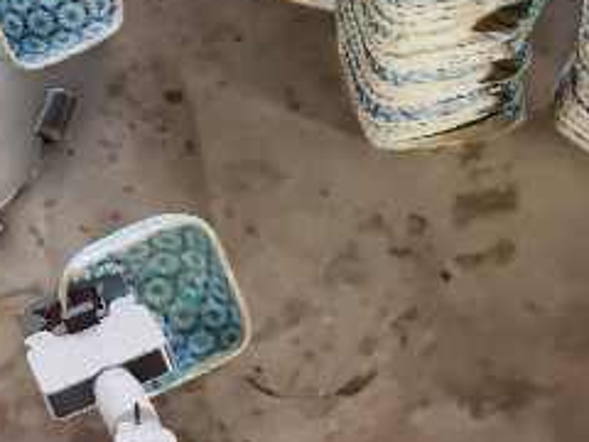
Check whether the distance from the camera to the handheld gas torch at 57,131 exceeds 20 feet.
No.
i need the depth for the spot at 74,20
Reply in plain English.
The camera is 8.3 feet from the spot at 74,20.
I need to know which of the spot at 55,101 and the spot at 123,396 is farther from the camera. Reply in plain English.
It would be the spot at 55,101.
